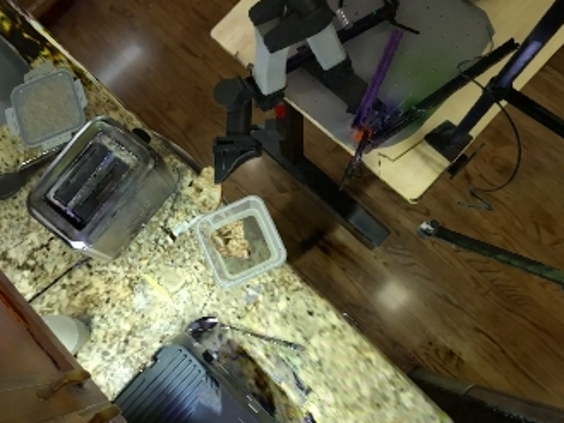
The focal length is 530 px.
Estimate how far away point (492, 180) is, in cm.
204.0
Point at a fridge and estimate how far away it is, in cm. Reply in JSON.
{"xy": [540, 411], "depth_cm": 89.6}
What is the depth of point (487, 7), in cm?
127.8
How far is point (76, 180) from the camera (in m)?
1.140
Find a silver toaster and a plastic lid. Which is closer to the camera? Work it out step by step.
Silver toaster: at (93, 178), depth ≈ 108.2 cm
Plastic lid: at (69, 103), depth ≈ 133.9 cm
Comparison: 108.2 < 133.9
Answer: silver toaster
